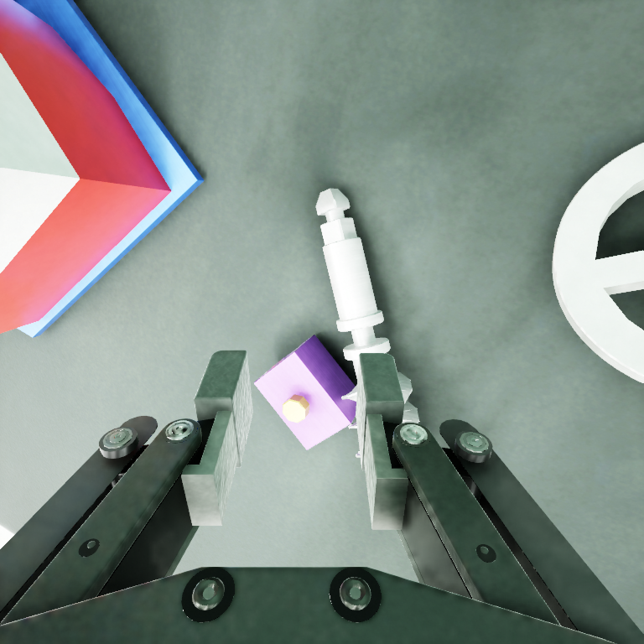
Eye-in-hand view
The distance from the camera to point (x=200, y=132) is 16.0 cm.
Measured from the camera, the farther of the handwheel at (x=573, y=290) and the purple block at (x=304, y=403) is the purple block.
Looking through the camera, point (x=587, y=559) is about 15.6 cm away.
The screw shaft at (x=352, y=295) appears at a camera distance of 14.0 cm.
Point (x=2, y=85) sits 11.2 cm from the camera.
